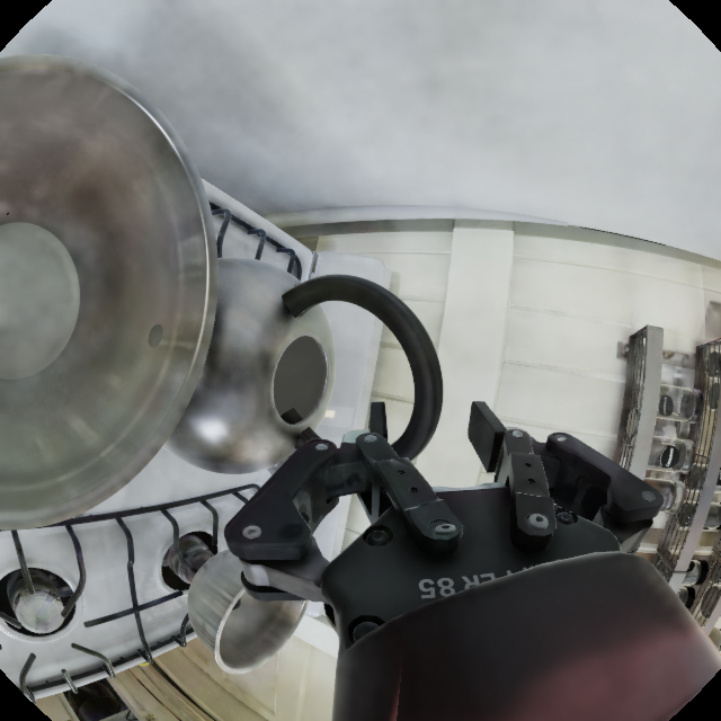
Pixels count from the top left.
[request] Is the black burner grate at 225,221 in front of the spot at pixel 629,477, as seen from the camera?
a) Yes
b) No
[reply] b
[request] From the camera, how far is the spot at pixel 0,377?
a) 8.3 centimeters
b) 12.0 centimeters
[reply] b
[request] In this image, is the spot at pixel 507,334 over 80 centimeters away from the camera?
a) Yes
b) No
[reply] b
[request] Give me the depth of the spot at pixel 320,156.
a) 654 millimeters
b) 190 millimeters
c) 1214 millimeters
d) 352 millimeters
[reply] d
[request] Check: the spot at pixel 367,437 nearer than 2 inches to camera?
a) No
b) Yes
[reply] a
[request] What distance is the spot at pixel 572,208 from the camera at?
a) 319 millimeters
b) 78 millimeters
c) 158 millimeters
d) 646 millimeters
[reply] a
